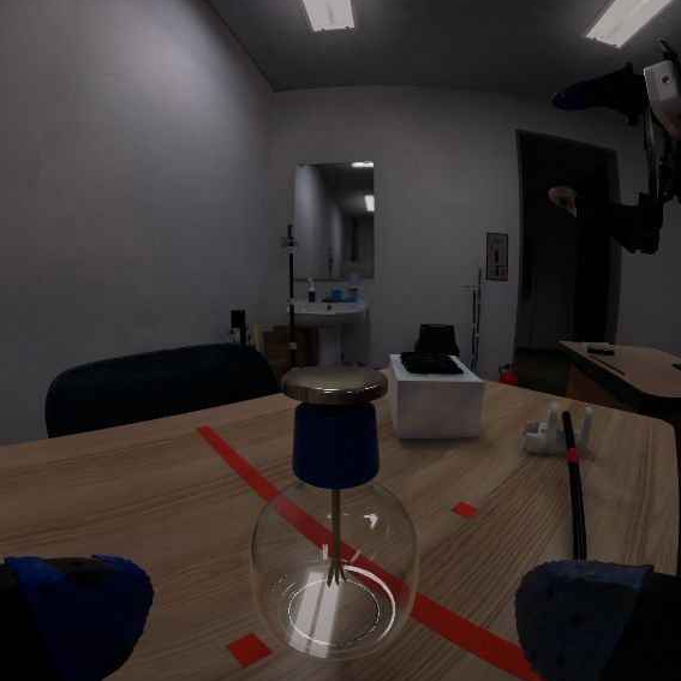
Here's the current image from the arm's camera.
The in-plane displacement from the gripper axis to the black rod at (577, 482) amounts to 22 cm right and 8 cm down.
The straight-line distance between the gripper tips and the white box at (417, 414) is 38 cm.
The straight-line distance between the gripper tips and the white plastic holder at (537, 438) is 40 cm.
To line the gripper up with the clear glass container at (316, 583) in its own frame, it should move 1 cm left and 5 cm down.
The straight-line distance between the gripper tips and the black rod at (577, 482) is 31 cm.
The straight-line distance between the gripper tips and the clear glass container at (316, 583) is 8 cm.
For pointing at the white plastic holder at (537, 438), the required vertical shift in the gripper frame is down.
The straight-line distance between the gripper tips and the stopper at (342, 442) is 8 cm.
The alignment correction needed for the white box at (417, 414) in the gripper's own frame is 9 cm right and 3 cm down.
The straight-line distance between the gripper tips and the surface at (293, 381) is 9 cm.
